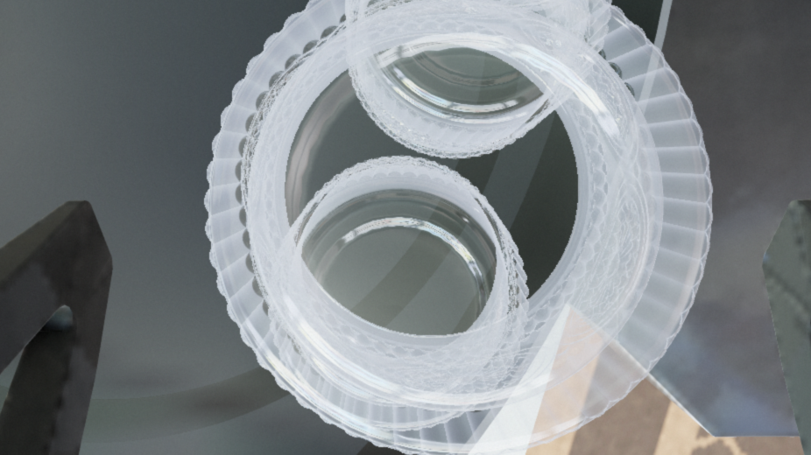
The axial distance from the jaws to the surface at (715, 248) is 0.249 meters.
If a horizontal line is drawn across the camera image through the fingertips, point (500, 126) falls above it.
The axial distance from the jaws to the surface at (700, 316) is 0.220 meters.
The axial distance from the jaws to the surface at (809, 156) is 0.288 meters.
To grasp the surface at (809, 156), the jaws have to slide right.
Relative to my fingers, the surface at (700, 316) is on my right.
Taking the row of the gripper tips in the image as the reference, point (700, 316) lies below it.
